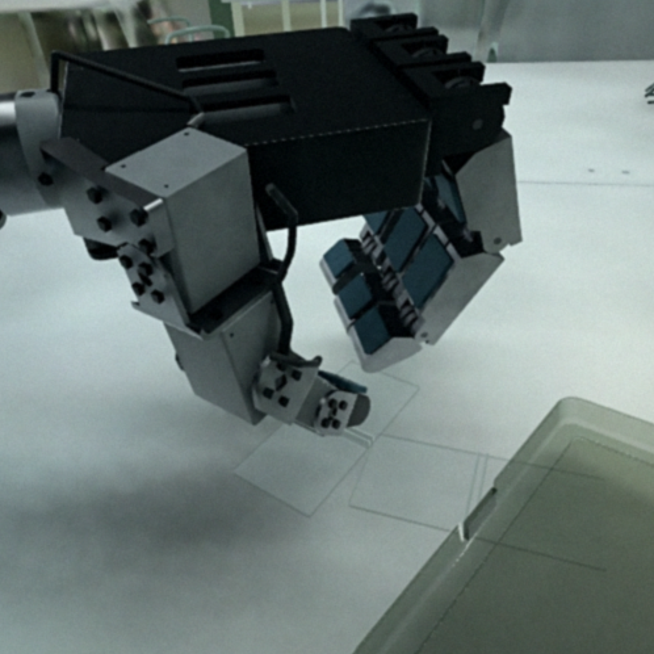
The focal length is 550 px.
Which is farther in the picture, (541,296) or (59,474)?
(541,296)

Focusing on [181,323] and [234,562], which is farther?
[234,562]

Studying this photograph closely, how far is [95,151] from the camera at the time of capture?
0.17 meters

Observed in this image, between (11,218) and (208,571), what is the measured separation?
0.47m

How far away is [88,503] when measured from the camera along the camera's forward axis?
0.27 m

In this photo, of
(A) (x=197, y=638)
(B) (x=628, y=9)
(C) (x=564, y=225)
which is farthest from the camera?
(B) (x=628, y=9)

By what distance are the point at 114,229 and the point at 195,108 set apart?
0.07 meters

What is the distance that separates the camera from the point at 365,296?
29.5 centimetres

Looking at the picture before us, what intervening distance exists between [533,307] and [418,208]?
0.492 feet

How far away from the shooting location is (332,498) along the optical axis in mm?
261

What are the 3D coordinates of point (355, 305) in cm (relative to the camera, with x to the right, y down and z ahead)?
(1.5, -1.2, 29.8)

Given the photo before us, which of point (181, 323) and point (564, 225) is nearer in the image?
point (181, 323)

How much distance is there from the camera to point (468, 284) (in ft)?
0.83

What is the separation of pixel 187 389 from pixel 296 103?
0.638ft

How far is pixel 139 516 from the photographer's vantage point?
25.8 centimetres

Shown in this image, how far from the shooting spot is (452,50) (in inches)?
69.35

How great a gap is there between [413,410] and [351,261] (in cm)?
9.0

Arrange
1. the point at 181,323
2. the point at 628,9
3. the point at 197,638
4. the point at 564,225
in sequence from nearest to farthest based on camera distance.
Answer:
the point at 181,323 < the point at 197,638 < the point at 564,225 < the point at 628,9

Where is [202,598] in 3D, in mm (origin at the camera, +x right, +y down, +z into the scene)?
(-51, 111, 225)

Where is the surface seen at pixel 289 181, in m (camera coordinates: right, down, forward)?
(-0.012, -0.049, 0.183)

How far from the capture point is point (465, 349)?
13.67 inches

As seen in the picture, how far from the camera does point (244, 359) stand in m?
0.17

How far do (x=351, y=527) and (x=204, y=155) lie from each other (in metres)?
0.18
